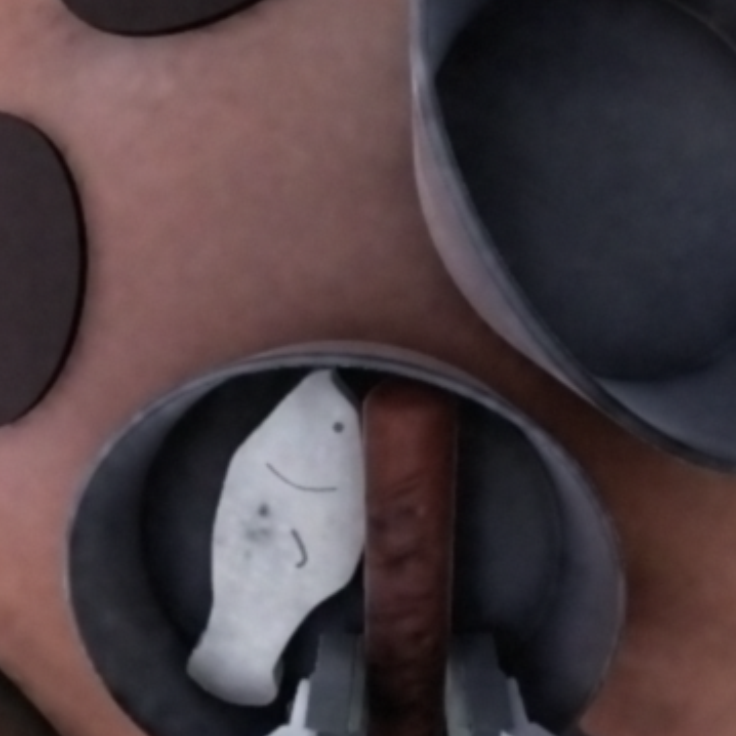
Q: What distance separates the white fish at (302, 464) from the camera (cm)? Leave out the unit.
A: 11.5
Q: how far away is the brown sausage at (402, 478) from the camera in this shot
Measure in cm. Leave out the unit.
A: 10.0
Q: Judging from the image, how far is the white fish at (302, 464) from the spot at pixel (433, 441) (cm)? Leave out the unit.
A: 3.2
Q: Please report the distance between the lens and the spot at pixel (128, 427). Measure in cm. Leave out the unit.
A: 9.1
